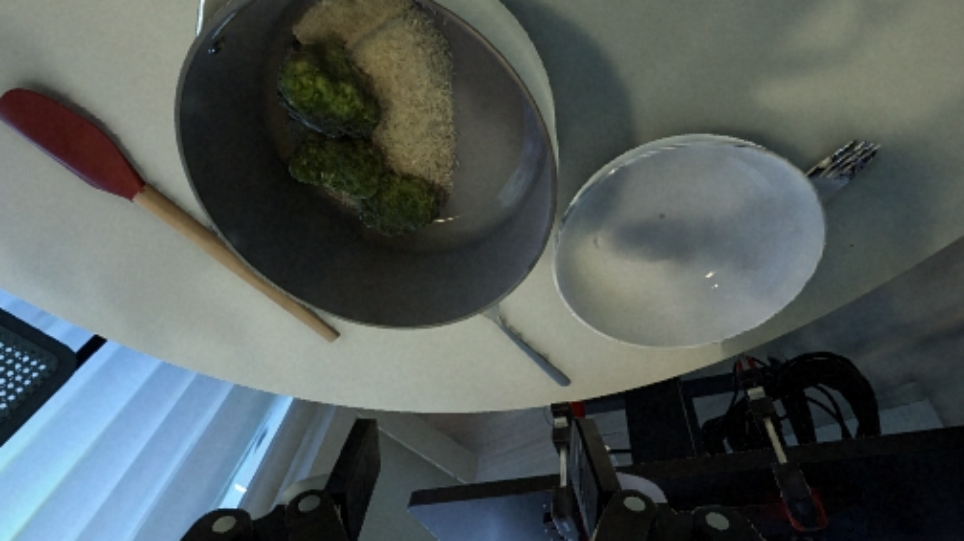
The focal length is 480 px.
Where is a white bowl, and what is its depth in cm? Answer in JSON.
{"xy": [710, 276], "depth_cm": 39.2}
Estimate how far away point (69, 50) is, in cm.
34.6
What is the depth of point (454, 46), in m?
0.298
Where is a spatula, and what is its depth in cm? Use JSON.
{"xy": [48, 129], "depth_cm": 37.2}
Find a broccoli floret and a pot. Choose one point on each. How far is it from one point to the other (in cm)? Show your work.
Broccoli floret: at (383, 211), depth: about 34.4 cm
Pot: at (324, 270), depth: about 33.5 cm
Offset across the image: about 5.8 cm
Depth offset = 34.4 - 33.5 = 0.9 cm
Straight-line distance = sqrt(offset across the image^2 + depth offset^2) = sqrt(5.8^2 + 0.9^2) = 5.9 cm
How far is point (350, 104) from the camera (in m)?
0.293
